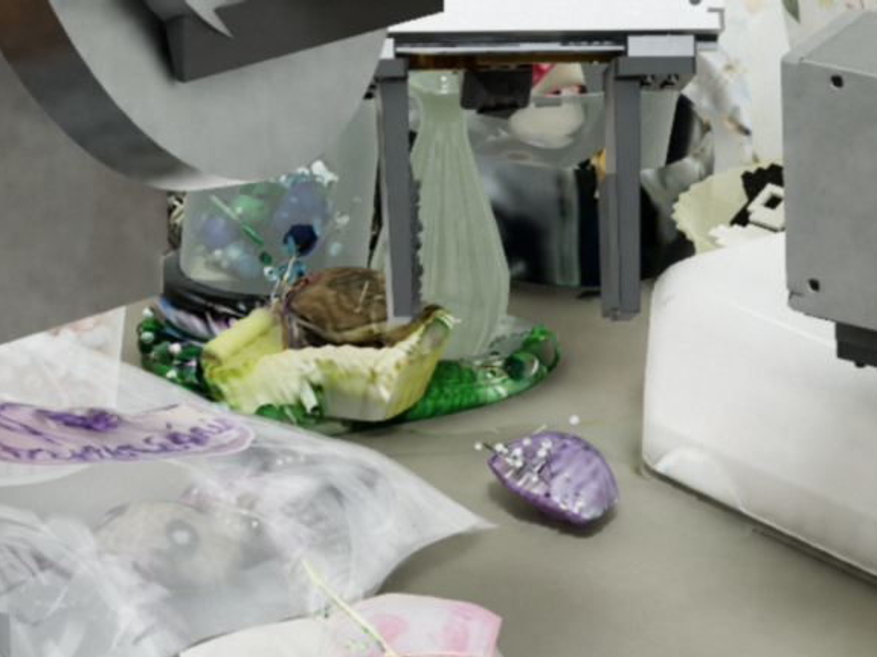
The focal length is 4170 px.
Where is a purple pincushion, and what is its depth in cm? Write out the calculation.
Location: (558, 462)
Edges: (511, 490), (606, 462)
Apparent size = √((606 − 511)² + (490 − 462)²) = 99 px
True size ≈ 3.7 cm
Distance from the camera = focal length × true size ÷ apparent size = 4170 × 3.7 ÷ 99 = 155.8 cm
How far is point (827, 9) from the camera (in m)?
1.48
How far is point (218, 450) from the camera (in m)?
1.44
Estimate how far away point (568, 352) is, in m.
1.68
